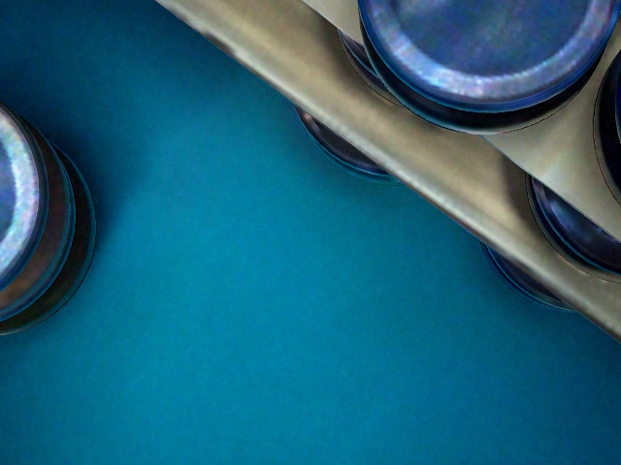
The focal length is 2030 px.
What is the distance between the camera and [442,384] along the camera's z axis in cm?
58.9

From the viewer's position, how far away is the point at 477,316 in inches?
23.27

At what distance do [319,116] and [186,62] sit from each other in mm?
68

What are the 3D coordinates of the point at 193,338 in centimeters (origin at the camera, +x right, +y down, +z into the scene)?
(-3.4, 3.1, 59.2)

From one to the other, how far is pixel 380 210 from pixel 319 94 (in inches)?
2.28

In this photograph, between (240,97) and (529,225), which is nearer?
(529,225)

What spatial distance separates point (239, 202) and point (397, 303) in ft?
0.181

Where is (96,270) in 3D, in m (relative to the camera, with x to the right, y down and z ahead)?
(-0.063, 0.011, 0.595)

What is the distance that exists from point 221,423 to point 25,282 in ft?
0.272

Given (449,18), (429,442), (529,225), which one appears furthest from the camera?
(429,442)

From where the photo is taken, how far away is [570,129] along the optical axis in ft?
1.645

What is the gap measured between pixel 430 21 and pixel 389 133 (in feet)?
0.289

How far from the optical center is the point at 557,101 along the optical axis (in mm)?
489

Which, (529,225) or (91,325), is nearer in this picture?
(529,225)

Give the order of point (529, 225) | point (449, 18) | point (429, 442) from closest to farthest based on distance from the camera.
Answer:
point (449, 18) → point (529, 225) → point (429, 442)

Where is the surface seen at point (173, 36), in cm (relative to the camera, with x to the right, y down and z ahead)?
(-4.1, -5.8, 60.2)

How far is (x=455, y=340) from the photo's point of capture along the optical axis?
1.937ft

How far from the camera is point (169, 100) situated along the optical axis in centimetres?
60.0

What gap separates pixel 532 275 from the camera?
1.782 feet

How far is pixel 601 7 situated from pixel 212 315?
0.588 ft

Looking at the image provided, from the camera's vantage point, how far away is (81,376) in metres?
0.592

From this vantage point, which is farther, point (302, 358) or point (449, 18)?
point (302, 358)

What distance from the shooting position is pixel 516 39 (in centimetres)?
46.1
